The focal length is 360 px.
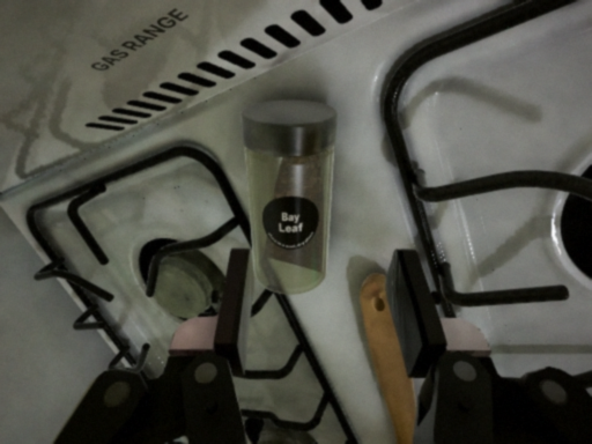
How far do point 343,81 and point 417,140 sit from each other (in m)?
0.05

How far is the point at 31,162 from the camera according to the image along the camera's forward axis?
0.22 metres

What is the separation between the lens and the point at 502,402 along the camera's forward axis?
8.7cm

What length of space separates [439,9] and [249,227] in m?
0.15

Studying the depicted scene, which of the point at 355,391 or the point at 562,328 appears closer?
the point at 562,328

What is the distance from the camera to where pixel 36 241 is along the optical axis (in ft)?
1.08

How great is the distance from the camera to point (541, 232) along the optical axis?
19.1 cm

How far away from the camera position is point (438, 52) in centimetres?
14.6

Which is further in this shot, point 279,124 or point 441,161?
point 441,161

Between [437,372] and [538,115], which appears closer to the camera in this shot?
[437,372]

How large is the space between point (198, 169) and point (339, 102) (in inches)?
4.90

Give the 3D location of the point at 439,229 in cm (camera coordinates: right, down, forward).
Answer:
(8.0, 0.4, 19.7)

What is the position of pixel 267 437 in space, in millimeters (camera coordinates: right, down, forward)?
(-31, 234, 386)

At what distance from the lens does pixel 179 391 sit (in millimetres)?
89

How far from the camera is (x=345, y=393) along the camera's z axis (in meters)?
0.28

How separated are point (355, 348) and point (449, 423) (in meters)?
0.18

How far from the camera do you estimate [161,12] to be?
0.10 meters
